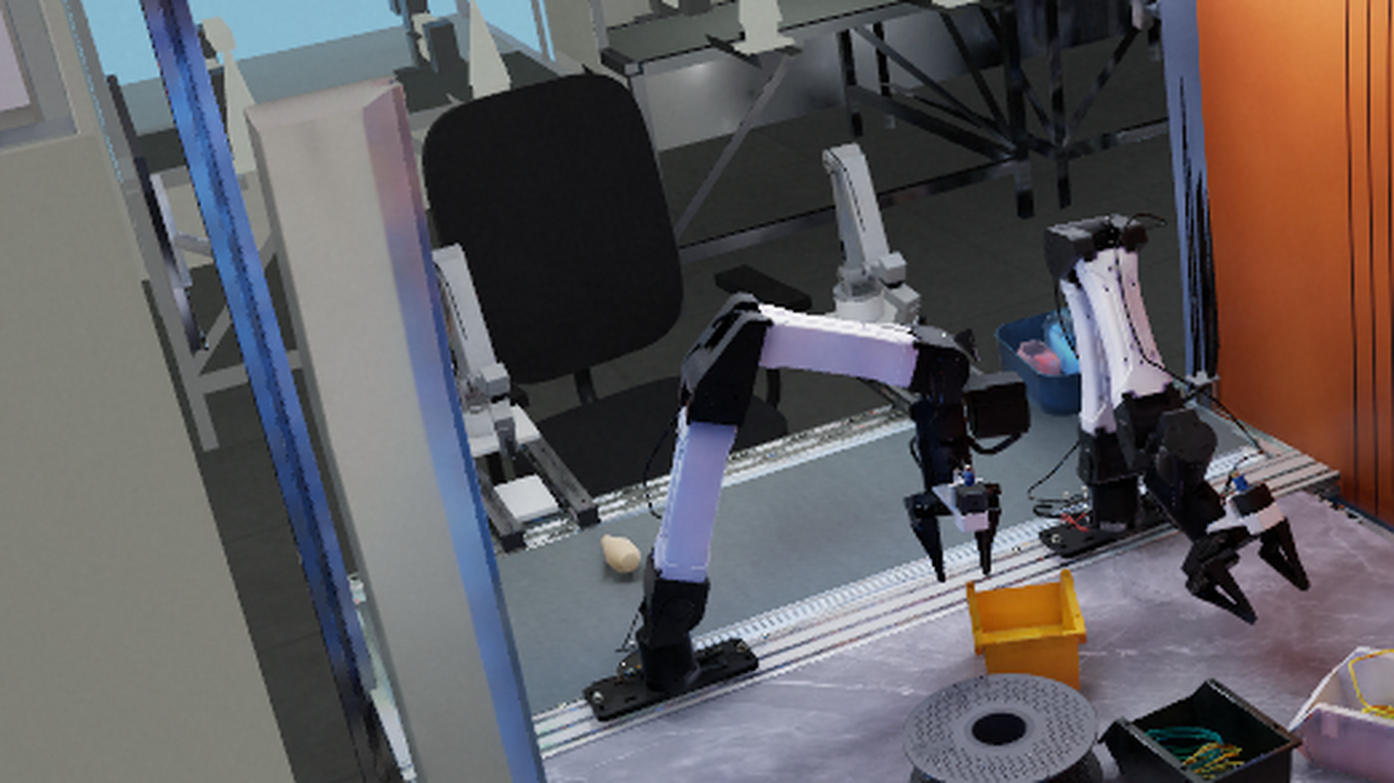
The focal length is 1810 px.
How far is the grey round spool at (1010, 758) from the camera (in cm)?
178.0
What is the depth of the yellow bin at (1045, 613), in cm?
193.8
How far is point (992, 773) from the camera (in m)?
1.768
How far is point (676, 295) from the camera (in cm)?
364.6
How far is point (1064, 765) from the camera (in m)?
1.764
